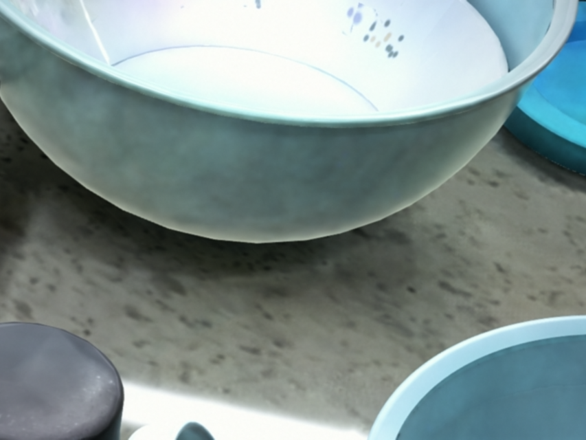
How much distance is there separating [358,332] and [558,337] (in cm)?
12.7

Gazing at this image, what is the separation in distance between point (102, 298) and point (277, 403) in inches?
2.85

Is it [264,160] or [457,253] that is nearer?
[264,160]

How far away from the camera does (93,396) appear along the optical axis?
0.502 meters

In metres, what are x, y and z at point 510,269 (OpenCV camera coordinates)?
(0.077, 0.017, 0.925)

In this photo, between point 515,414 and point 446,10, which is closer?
point 515,414

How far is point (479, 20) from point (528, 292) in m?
0.100

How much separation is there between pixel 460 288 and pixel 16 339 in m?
0.415

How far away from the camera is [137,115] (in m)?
0.816

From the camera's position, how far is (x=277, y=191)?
834 millimetres

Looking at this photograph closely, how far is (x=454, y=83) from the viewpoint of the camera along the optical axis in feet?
3.055

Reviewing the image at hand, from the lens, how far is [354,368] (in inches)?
34.13

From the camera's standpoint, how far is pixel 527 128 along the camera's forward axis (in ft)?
3.232

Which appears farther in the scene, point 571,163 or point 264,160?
point 571,163

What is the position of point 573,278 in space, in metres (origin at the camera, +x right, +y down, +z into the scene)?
(0.099, 0.020, 0.928)

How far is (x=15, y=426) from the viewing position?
0.491m

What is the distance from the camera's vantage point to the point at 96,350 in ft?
1.682
